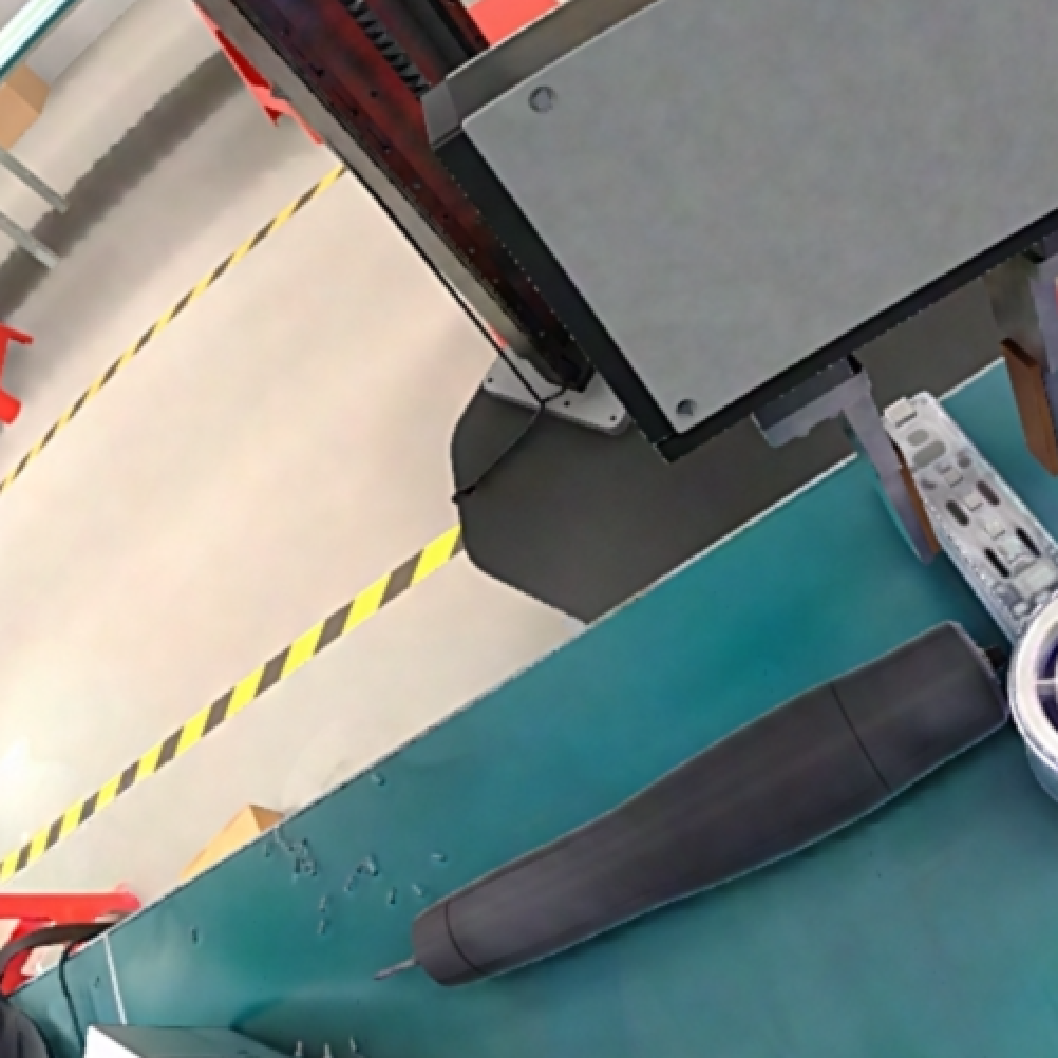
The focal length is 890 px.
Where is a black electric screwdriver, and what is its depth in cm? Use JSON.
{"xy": [628, 847], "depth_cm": 25.5}
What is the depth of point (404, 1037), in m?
0.295
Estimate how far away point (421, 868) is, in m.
0.321
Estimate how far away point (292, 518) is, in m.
1.492
